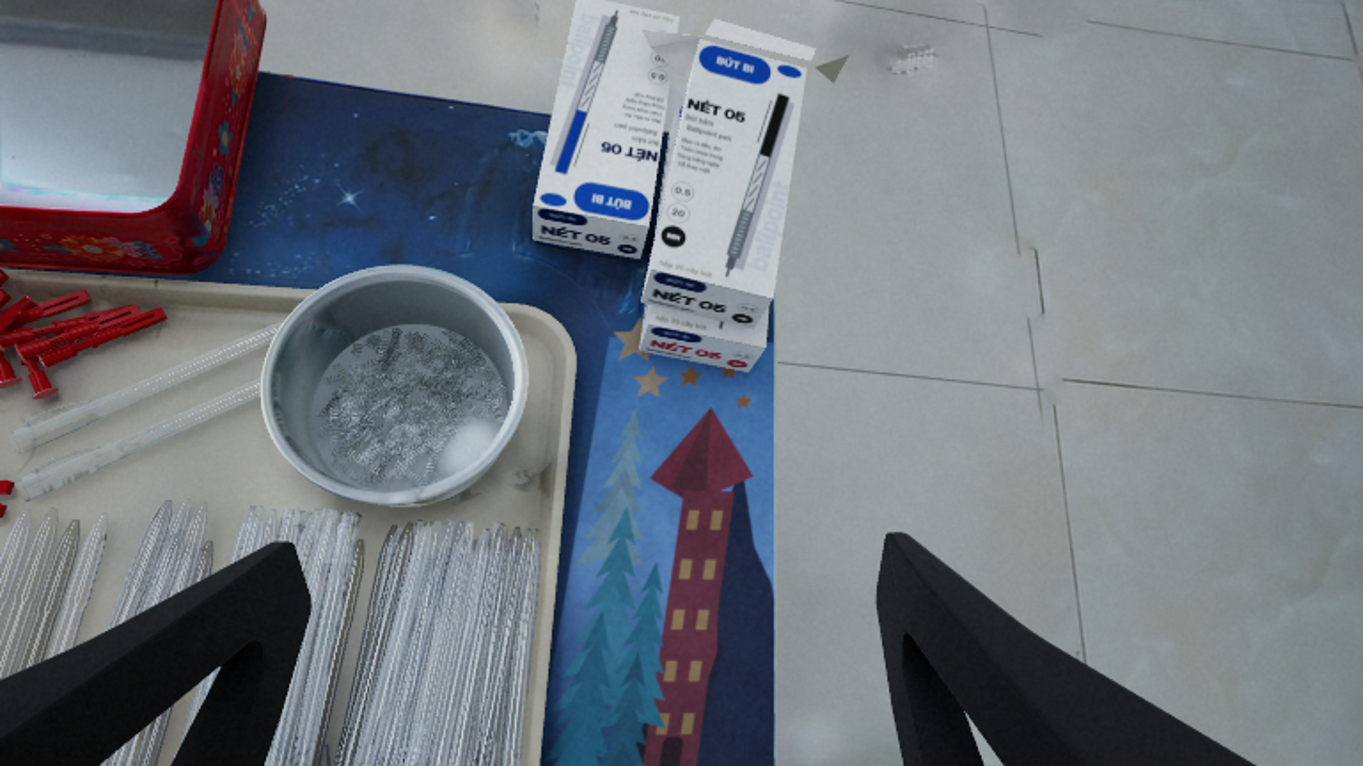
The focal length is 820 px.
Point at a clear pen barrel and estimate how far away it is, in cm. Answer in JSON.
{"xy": [492, 719], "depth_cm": 35.9}
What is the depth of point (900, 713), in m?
0.11
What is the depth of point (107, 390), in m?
0.41
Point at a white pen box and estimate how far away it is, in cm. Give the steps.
Pixel: (606, 109)
Endpoints: (552, 117), (661, 136)
Span in pixels = sqrt((661 - 552)^2 + (136 - 117)^2) = 111 px
Actual span ≈ 6.3 cm
Distance from the camera = focal length * actual span / span in pixels = 820 * 6.3 / 111 = 46.5 cm
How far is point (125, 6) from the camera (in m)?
0.48
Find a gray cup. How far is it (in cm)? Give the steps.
Pixel: (290, 428)
Endpoints: (261, 385), (528, 385)
Span in pixels = 528 - 261 = 267 px
Actual span ≈ 11.4 cm
Distance from the camera = focal length * actual span / span in pixels = 820 * 11.4 / 267 = 35.0 cm
